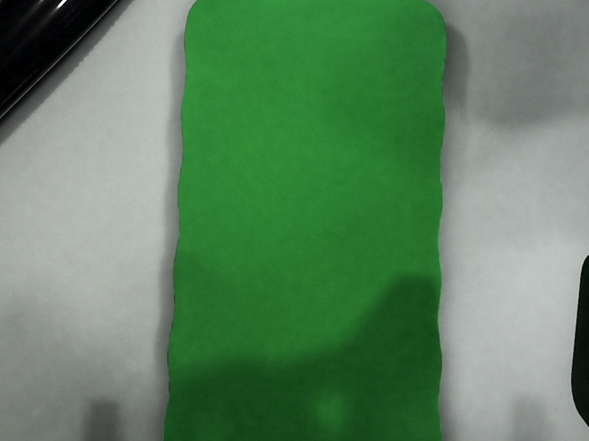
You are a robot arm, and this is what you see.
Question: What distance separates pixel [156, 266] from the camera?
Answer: 16.6cm.

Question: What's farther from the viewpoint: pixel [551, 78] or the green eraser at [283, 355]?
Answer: Pixel [551, 78].

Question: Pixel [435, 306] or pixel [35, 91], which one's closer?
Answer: Pixel [435, 306].

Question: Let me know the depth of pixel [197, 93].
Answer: 14.9cm.

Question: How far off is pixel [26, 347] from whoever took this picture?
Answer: 16.5cm.

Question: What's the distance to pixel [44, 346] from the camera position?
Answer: 16.5cm.

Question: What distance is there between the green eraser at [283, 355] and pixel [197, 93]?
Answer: 5.7cm.

